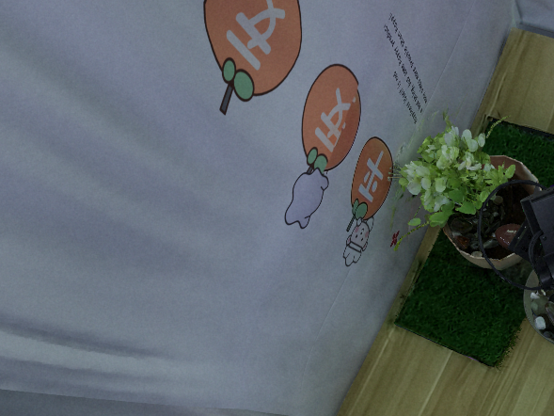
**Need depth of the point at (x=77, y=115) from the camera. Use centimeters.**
43.7 centimetres

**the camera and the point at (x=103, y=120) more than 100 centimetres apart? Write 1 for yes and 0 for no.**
0

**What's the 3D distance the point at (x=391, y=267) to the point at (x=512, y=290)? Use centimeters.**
25.0 centimetres

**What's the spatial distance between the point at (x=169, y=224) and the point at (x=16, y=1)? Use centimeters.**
27.3 centimetres

